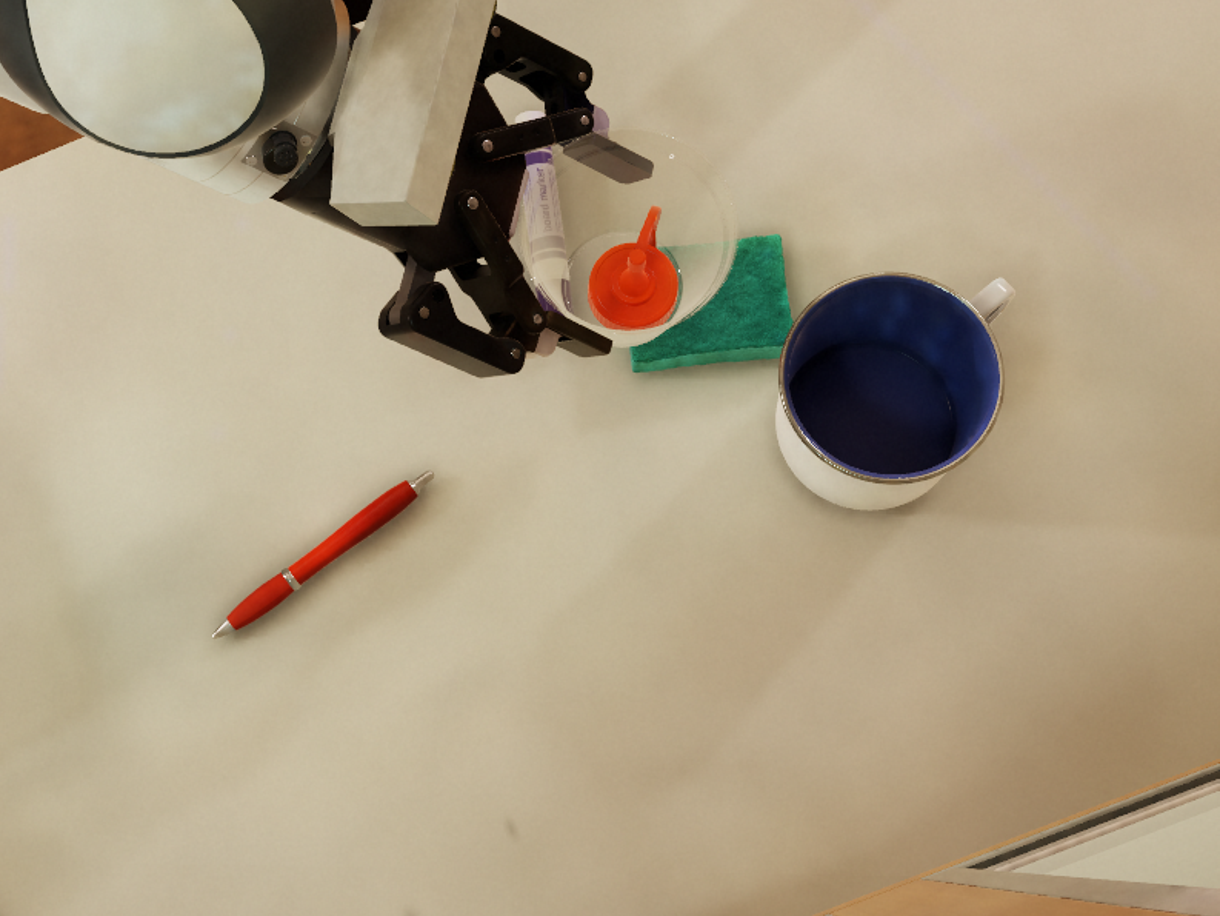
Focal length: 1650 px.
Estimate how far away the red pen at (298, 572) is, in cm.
82.2
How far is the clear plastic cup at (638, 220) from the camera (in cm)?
69.4
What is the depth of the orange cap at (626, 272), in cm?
75.5
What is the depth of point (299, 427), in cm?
85.2
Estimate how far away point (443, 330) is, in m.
0.671
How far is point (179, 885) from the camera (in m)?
0.810
